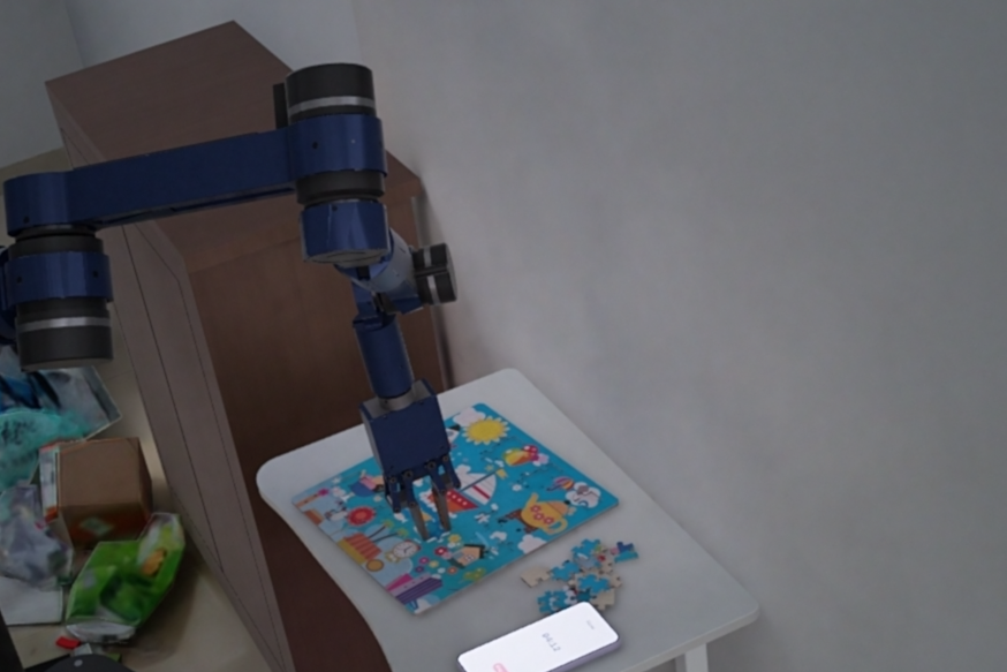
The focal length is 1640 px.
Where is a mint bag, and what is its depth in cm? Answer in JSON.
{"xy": [19, 458], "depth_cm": 344.9}
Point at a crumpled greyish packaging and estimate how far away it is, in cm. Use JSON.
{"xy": [35, 549], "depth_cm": 331.3}
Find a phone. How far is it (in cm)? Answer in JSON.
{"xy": [574, 624], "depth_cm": 181.9}
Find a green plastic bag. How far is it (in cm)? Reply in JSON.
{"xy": [96, 595], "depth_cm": 312.4}
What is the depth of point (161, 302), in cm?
259.1
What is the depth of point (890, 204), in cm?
131.3
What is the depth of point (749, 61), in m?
1.429
